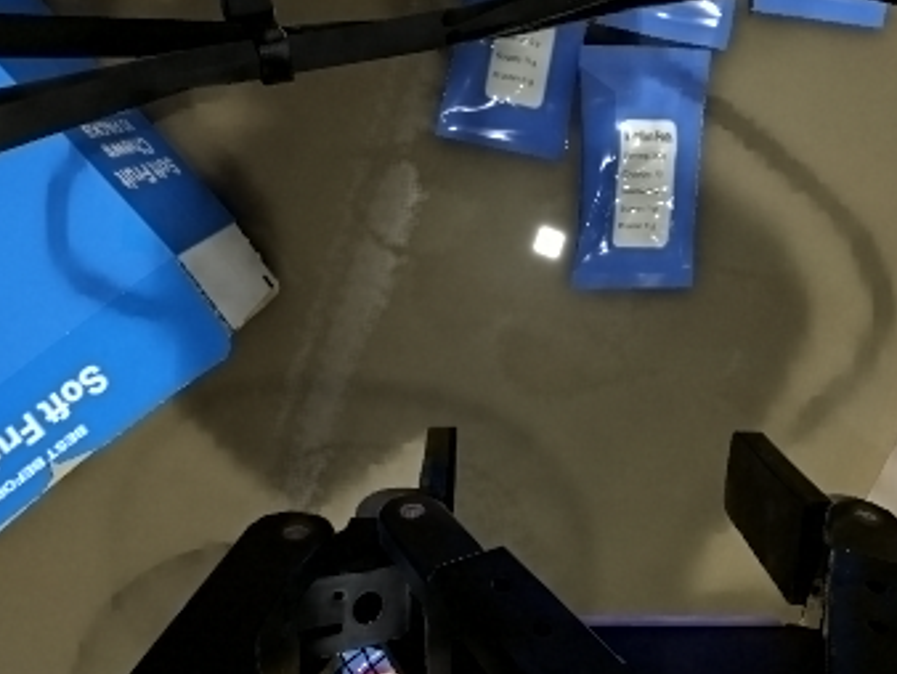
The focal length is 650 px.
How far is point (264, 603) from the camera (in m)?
0.087
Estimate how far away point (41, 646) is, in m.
0.292
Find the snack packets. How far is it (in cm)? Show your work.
Position in the image: (617, 144)
Opposite edges: (639, 286), (645, 45)
Apparent size = √((645 - 639)² + (286 - 45)²) = 241 px
Physical size ≈ 9.0 cm
Distance = focal length × physical size / apparent size = 650 × 9.0 / 241 = 24.3 cm
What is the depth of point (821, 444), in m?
0.292
